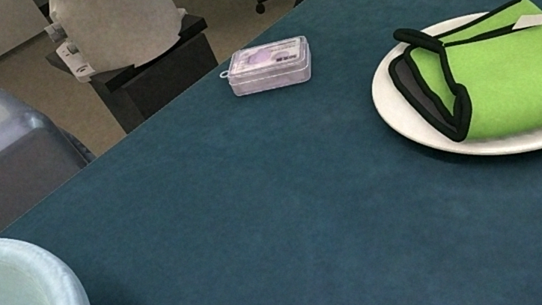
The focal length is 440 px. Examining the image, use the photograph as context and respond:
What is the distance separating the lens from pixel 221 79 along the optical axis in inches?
21.14

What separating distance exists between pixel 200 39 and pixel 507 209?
0.499 metres

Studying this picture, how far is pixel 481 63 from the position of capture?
0.366 meters

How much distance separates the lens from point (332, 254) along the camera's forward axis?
0.983 ft

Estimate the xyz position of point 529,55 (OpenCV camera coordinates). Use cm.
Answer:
(21.5, -8.0, 34.8)

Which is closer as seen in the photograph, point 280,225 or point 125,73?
point 280,225

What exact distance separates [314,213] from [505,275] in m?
0.142

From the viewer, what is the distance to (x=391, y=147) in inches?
14.18

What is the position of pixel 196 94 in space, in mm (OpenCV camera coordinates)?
(-83, -65, 529)

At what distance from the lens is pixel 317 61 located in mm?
500

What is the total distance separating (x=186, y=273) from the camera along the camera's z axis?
33.1cm

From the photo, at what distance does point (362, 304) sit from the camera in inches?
10.39

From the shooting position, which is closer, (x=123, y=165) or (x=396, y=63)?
(x=396, y=63)

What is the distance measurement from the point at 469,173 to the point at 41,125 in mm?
524

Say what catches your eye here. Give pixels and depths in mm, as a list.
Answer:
- clear purple box [273,58]: 482 mm

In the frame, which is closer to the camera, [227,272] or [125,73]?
[227,272]

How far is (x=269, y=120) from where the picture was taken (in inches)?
17.53

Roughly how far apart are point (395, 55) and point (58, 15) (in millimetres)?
418
